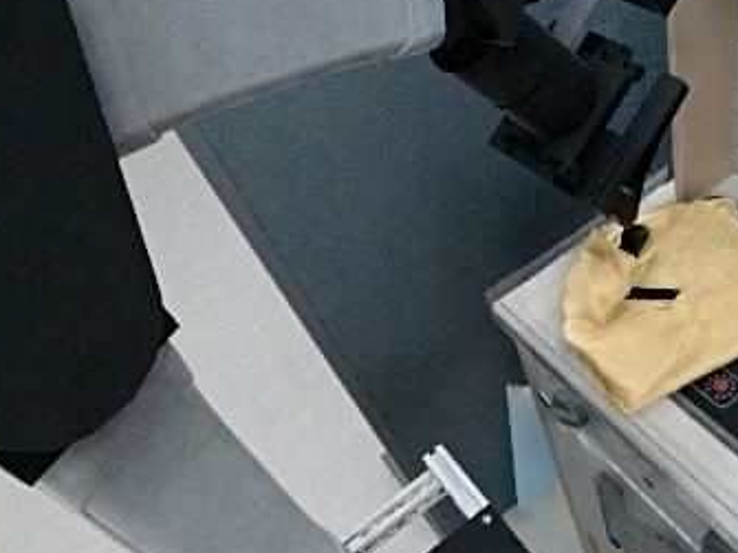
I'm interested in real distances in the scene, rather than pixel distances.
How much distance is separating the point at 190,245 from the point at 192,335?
353 mm

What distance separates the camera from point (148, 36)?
23.0 cm

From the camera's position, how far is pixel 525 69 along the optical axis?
412 millimetres

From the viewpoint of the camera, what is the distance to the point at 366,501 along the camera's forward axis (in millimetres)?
1355

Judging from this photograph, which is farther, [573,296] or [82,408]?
[573,296]

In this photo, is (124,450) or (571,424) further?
(571,424)

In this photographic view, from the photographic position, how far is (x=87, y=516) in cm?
26.6

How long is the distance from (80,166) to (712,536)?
49.0cm

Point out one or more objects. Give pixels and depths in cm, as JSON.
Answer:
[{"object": "yellow cloth", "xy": [675, 333], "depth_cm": 55.3}]

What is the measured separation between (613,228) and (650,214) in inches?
1.79

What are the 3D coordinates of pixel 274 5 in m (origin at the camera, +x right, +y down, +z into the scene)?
(-0.031, -0.095, 0.267)

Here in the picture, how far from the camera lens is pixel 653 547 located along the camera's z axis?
23.66 inches

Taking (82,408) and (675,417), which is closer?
(82,408)

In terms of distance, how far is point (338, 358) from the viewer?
834 millimetres

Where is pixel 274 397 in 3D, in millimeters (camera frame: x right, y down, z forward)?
(-196, 264, 1614)

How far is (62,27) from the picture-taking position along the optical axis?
19.2cm

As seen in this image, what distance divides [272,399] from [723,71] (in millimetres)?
1228

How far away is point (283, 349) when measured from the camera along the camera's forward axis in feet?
5.600
